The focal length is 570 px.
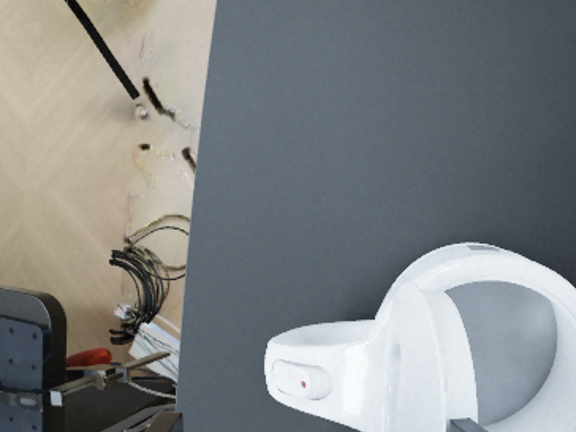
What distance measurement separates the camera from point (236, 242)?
43.8 centimetres

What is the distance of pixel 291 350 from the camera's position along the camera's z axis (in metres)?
0.274

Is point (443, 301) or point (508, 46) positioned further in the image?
point (508, 46)

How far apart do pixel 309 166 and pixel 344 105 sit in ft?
0.175

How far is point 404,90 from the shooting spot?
1.348ft

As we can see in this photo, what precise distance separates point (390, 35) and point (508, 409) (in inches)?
11.25

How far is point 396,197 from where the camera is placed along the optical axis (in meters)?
0.409

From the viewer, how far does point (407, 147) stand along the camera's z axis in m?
0.408

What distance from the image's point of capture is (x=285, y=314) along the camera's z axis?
0.425 metres

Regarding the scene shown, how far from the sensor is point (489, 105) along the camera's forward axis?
0.394m

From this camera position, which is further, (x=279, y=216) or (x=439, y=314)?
(x=279, y=216)

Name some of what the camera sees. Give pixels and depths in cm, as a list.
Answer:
- white electric kettle [454, 348]: 17.2 cm

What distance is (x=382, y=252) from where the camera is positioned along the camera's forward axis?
1.344 feet

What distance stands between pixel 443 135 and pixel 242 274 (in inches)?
7.22

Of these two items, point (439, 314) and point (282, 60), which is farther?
point (282, 60)

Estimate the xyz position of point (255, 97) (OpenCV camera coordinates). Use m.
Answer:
(-0.025, -0.093, 0.440)

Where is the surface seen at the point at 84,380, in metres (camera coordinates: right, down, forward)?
(-0.203, 0.163, 0.530)

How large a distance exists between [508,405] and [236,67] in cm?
32.7
